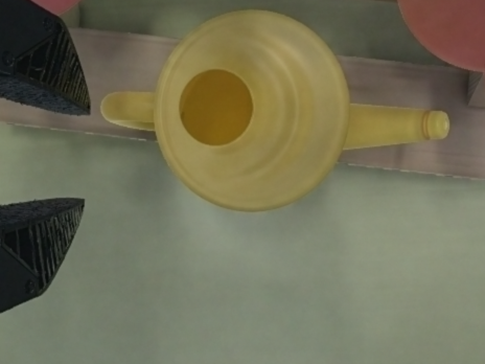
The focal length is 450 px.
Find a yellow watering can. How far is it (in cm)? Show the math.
Position in the image: (285, 104)
Endpoints: (219, 206), (322, 40)
Apparent span = sqrt((322 - 219)^2 + (206 - 40)^2) = 195 px
True span: about 9.3 cm
Distance = focal length * true span / apparent span = 450 * 9.3 / 195 = 21.5 cm
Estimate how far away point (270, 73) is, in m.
0.22
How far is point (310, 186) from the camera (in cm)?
21.0
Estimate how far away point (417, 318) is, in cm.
36.5
